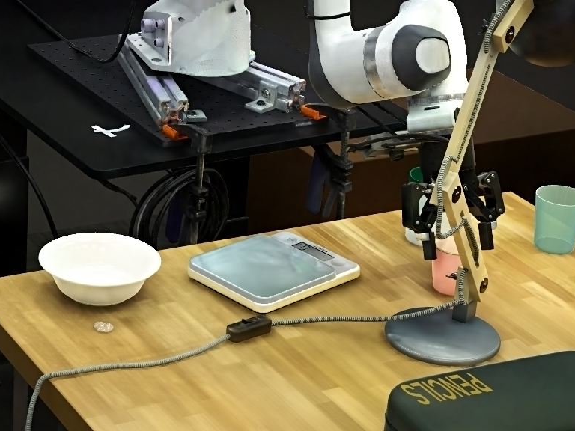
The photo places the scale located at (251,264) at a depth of 2.30m.
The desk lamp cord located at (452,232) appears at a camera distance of 2.07m.
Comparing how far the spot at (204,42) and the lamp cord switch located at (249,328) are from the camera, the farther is the spot at (204,42).
